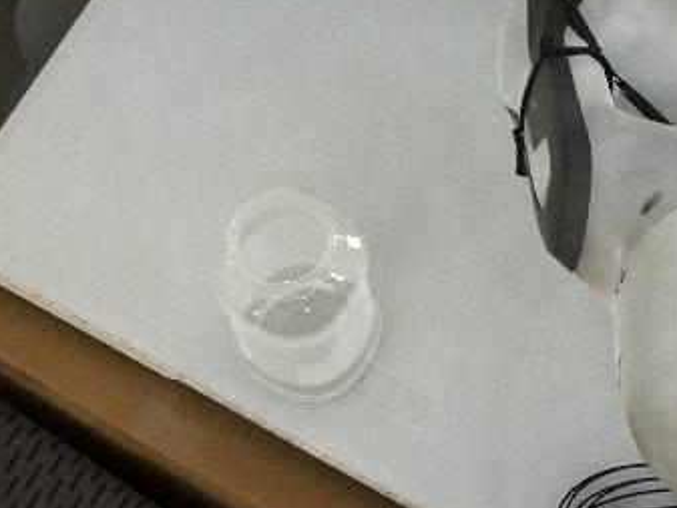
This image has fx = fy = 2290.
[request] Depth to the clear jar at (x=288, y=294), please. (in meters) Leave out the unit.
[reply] 1.25
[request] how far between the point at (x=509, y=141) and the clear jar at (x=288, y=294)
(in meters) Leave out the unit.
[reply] 0.26
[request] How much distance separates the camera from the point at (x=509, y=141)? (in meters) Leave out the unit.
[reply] 1.45
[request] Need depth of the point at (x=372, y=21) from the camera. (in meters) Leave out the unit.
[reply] 1.48
